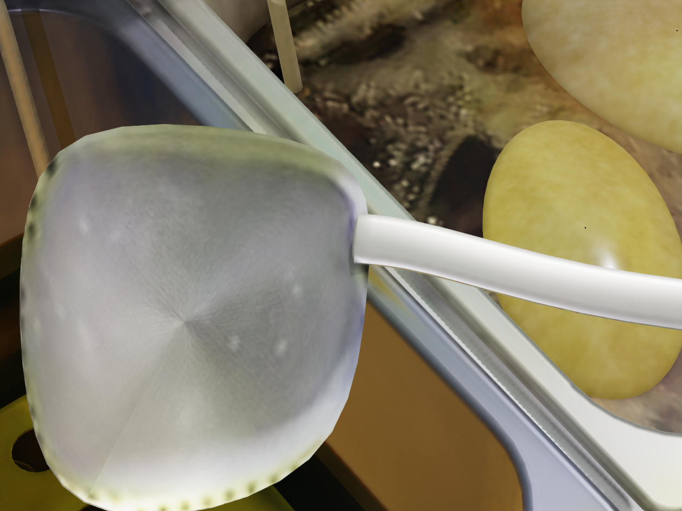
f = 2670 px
I need to know which of pixel <591, 51> and the steel spatula at <190, 319> is farther from the camera.
Looking at pixel <591, 51> and the steel spatula at <190, 319>, the one further back is pixel <591, 51>.
Estimate, in the real 3D scene, the distance from the steel spatula at <190, 319> to pixel <9, 190>. (Unit: mm)
The direct distance between the steel spatula at <190, 319> and pixel <9, 190> works out to 368mm.
Pixel <9, 190> or pixel <348, 192>, farther from camera?
Of pixel <9, 190> and pixel <348, 192>, the one with the larger depth is pixel <9, 190>.
Is pixel <204, 179> nearer to the point the photo was taken from than pixel <433, 448>? Yes or no?
Yes
Distance from camera to pixel <295, 264>: does it exceed 320mm? Yes or no?
Yes
Along the viewing direction, how far away is pixel <198, 189> in mm?
From the viewpoint of this photo, pixel <198, 189> is 683mm away.
